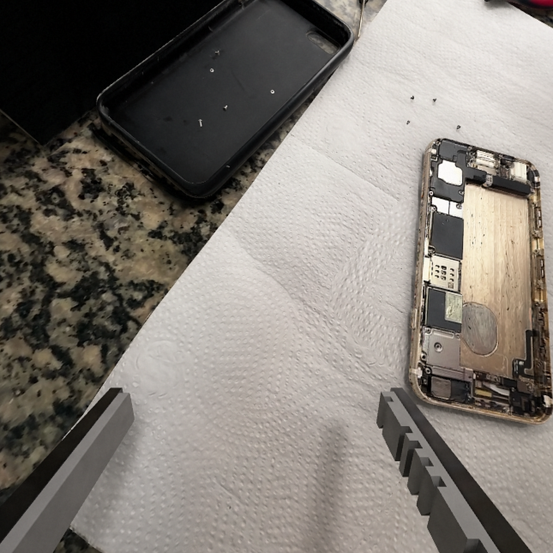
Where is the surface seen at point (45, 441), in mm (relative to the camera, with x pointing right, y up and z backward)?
(-89, -63, -94)

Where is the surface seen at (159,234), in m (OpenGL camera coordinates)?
(-0.055, 0.020, -0.114)

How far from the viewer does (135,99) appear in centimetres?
12.3

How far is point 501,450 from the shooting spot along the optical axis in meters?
0.12

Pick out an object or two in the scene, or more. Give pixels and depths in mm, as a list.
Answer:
- black phone case [177, 101]: 126 mm
- gold opened phone [486, 325]: 124 mm

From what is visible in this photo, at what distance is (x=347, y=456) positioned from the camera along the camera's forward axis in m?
0.10

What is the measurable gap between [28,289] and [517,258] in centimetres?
23.7

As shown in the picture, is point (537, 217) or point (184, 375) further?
point (537, 217)

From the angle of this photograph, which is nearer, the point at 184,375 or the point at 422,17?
the point at 184,375

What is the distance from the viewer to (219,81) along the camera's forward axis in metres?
0.13

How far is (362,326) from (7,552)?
116 mm

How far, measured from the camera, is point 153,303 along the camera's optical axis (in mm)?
108

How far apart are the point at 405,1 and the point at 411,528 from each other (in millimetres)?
296

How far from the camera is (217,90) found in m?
0.13

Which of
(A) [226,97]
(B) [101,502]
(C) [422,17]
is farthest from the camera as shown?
(C) [422,17]

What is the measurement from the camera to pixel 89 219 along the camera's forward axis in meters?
0.11

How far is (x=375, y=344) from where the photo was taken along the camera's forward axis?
0.382 feet

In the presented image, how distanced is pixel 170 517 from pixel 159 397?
42mm
